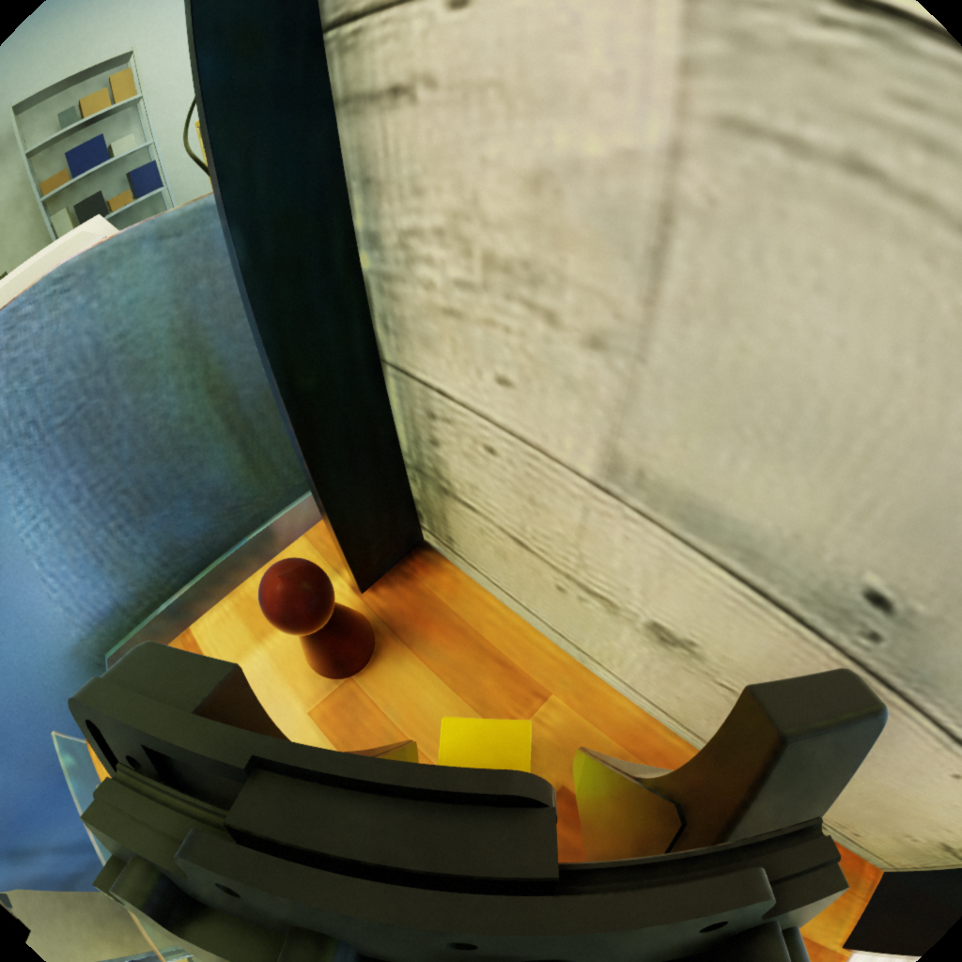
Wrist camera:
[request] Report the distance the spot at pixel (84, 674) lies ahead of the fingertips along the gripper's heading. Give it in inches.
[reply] 1.7 inches
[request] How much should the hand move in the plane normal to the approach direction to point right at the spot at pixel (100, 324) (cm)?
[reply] left: 20.8 centimetres and up: 16.5 centimetres
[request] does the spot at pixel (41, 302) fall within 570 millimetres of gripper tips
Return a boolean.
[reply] true
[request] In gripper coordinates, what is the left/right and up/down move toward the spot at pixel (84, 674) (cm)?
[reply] left: 30.7 centimetres and down: 6.9 centimetres
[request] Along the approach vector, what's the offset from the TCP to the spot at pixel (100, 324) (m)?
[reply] 0.058 metres
